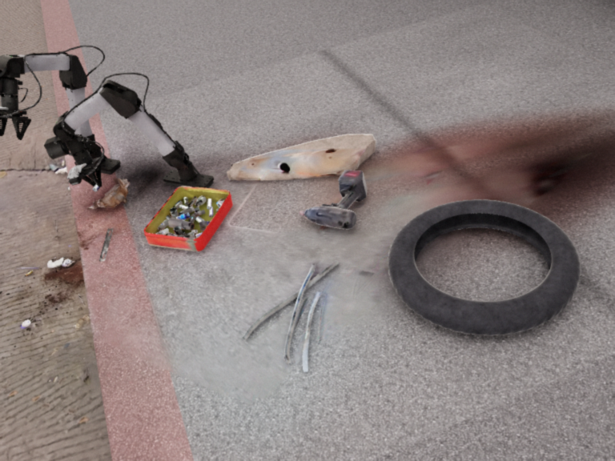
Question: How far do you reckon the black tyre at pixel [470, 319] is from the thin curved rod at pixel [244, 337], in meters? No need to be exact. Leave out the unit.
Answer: 0.6

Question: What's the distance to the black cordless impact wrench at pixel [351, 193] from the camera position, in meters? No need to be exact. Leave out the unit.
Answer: 2.2

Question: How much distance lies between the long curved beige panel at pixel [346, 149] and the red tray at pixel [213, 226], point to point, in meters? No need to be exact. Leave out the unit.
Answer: 0.6

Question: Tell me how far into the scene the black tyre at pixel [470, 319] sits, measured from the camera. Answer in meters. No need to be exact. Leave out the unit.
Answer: 1.7

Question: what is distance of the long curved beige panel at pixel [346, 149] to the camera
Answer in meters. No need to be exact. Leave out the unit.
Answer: 2.4

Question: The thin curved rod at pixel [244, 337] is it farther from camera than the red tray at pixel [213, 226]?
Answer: No

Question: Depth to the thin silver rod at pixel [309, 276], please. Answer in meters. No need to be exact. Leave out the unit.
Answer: 1.9

